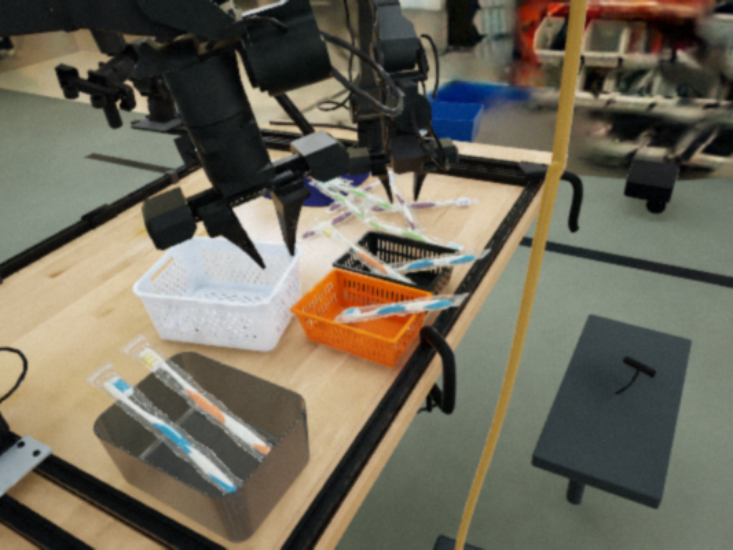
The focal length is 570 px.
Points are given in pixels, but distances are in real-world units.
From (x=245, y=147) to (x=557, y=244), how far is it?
6.740ft

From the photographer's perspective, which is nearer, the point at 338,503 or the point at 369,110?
the point at 338,503

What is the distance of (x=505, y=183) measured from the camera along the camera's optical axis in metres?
1.126

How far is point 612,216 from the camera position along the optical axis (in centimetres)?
248.3

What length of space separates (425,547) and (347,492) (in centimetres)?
85.1

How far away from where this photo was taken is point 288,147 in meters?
1.354

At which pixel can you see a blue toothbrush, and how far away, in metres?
(169, 431), 0.575 metres

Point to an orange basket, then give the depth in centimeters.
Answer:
(394, 330), 77.5 centimeters

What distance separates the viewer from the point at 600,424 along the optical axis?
3.497 feet

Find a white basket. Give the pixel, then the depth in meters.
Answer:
[272, 303], 0.728 meters

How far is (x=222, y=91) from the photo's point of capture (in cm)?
44.6

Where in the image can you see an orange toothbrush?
(330,228)

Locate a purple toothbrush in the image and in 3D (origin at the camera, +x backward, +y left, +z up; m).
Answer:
[469, 201], at (-1.055, -0.192, 0.137)

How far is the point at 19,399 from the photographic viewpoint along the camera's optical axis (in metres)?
0.720

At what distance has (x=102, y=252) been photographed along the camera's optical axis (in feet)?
3.339

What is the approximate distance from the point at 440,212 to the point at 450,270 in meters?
0.248

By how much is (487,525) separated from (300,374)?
2.790ft

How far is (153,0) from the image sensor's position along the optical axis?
0.393 metres

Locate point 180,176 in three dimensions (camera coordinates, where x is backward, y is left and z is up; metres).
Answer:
(-1.260, 0.411, 0.218)

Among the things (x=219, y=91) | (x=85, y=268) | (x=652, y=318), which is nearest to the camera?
(x=219, y=91)

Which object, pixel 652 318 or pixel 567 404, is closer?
pixel 567 404

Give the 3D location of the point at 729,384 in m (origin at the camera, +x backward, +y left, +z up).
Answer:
(-1.638, -1.050, -0.316)
